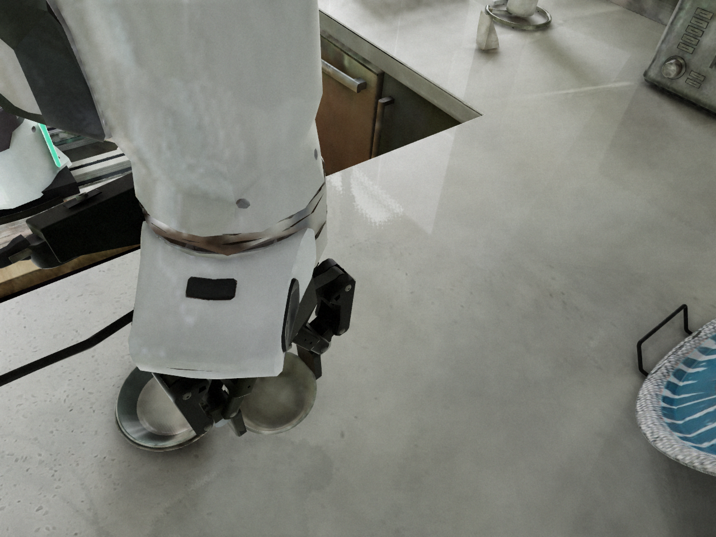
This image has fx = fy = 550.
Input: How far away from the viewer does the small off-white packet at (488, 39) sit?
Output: 1033 millimeters
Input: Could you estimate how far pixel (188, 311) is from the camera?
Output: 230 millimeters
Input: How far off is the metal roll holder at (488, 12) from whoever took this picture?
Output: 1148 millimeters
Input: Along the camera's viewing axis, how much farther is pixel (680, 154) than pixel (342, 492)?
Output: 398 millimeters
